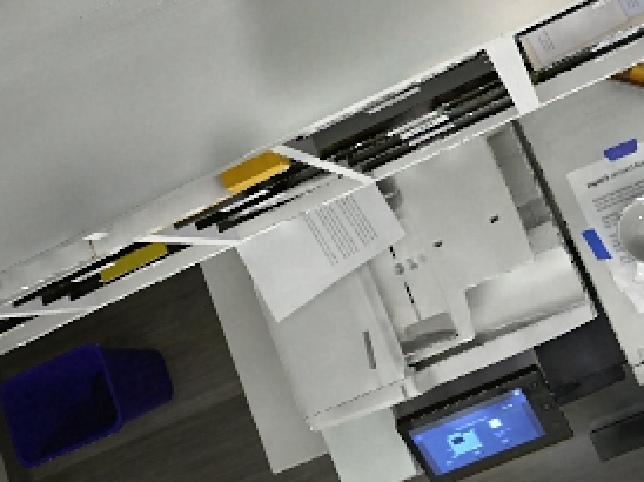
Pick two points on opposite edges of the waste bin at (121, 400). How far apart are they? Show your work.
Physical span ≈ 27.4 cm
Edges: (66, 353), (102, 437)
Span in pixels = √((102 − 66)² + (437 − 353)²) = 91 px
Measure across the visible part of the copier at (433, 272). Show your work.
Physical span ≈ 54.1 cm
Edges: (275, 342), (552, 220)
Span in pixels = √((552 − 275)² + (342 − 220)²) = 303 px
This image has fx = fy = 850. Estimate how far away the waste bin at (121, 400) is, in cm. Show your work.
Distance from the camera = focal length × physical span / span in pixels = 850 × 27.4 / 91 = 255.9 cm
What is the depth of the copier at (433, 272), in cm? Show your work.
Distance from the camera = focal length × physical span / span in pixels = 850 × 54.1 / 303 = 151.8 cm
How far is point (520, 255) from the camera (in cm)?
144.8
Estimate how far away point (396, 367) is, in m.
1.472
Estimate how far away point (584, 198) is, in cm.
156.8
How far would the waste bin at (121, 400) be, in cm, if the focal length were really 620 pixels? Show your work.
Distance from the camera = focal length × physical span / span in pixels = 620 × 27.4 / 91 = 186.7 cm
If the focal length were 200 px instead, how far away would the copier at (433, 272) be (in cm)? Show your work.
Distance from the camera = focal length × physical span / span in pixels = 200 × 54.1 / 303 = 35.7 cm
